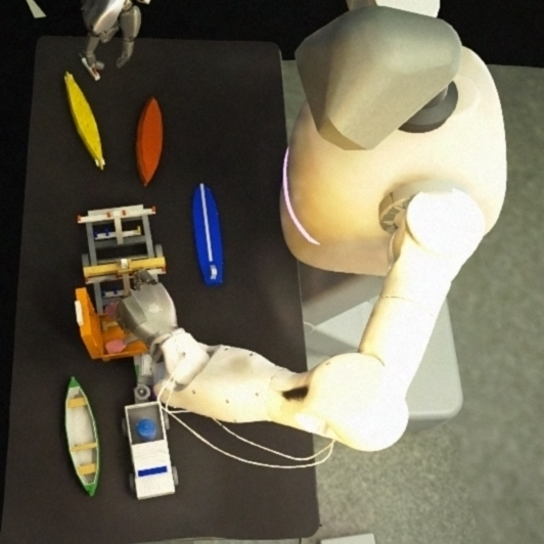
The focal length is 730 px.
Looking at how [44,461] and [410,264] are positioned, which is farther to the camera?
[44,461]

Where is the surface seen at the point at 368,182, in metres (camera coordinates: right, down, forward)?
(0.151, -0.140, 1.172)

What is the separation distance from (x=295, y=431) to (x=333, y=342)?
0.53 metres

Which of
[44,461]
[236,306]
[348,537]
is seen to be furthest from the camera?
[348,537]

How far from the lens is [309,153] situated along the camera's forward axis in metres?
1.24

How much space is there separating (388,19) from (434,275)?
357 millimetres

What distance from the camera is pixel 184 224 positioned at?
162.0 cm

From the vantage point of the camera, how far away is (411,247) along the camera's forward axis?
1.08m

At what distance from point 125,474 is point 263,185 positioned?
0.71 meters

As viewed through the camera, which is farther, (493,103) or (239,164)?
(239,164)

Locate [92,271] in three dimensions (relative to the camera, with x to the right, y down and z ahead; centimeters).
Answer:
(-33.0, -0.1, 133.6)

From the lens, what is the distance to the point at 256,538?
53.80 inches

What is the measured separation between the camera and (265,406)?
3.500 ft

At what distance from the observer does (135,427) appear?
1387mm

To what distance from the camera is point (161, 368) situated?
118.9 centimetres

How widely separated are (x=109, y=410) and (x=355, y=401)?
2.080 ft

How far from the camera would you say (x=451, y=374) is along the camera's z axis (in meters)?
2.12
